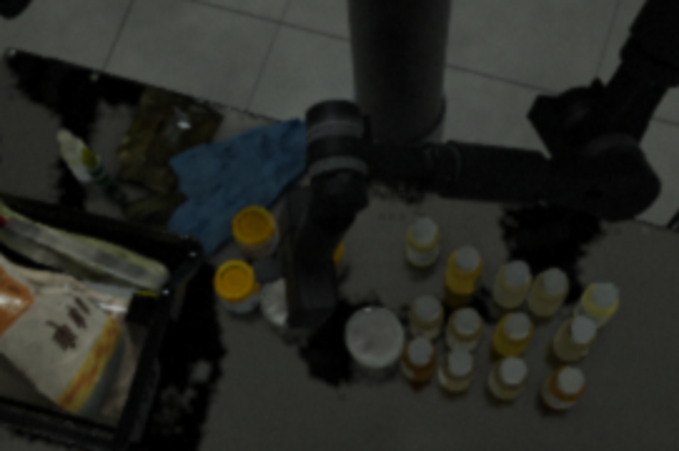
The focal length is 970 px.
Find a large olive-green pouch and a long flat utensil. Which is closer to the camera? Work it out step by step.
Large olive-green pouch: at (161, 139), depth ≈ 136.3 cm
Long flat utensil: at (88, 251), depth ≈ 123.7 cm
Depths: 123.7 < 136.3
Closer: long flat utensil
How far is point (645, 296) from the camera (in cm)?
124.8
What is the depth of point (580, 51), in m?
2.699
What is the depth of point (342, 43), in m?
2.787
